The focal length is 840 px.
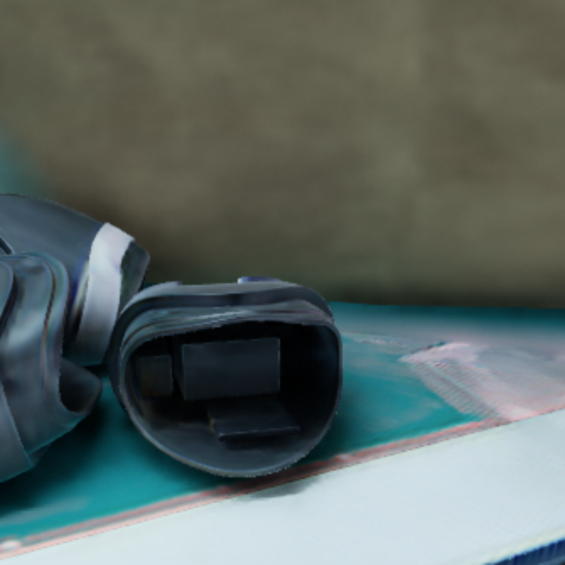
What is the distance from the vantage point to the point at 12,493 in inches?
6.98

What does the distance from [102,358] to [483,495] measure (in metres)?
0.105

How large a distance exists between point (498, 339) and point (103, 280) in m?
0.119

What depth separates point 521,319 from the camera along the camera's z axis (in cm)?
26.6

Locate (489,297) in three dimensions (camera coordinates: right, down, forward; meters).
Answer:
(0.067, 0.005, 0.270)

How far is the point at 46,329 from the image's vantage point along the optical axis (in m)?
0.176

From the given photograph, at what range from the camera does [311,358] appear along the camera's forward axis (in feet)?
0.693

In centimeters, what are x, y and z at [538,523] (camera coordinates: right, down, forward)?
(5.5, 5.1, 17.5)

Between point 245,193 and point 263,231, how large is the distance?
0.048ft

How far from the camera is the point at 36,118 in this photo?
24.4 centimetres

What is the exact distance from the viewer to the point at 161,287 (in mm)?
206

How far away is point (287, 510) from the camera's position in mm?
176

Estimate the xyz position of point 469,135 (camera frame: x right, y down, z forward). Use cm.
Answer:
(5.0, -3.9, 22.5)

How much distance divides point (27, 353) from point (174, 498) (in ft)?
0.143

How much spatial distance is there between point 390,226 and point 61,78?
0.101 m

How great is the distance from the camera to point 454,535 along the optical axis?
6.71 inches

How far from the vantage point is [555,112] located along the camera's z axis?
22.1 centimetres
